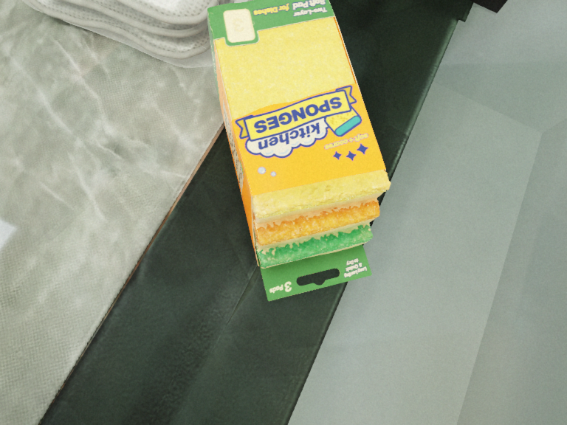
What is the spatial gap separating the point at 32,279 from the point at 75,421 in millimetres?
83

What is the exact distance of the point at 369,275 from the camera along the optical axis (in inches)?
9.39

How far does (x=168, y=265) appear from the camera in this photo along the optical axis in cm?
23.0

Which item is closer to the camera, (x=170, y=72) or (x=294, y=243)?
(x=294, y=243)

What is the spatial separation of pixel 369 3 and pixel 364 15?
0.014m

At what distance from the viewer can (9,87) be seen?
25.3 centimetres

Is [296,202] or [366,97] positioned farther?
[366,97]

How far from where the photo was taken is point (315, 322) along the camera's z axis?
229mm

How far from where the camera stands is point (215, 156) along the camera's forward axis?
25.3cm

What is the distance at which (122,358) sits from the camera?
0.213 m

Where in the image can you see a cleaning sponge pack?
[295, 67]

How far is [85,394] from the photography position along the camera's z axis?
20.6 centimetres

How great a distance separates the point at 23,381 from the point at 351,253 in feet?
0.657

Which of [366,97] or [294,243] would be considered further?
[366,97]

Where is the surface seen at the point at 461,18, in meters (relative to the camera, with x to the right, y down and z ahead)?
(0.146, -0.160, 0.308)

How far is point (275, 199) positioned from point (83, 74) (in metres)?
0.181

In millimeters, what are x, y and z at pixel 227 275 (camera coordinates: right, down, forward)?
(-34, 39, 232)

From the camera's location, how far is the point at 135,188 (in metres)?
0.242
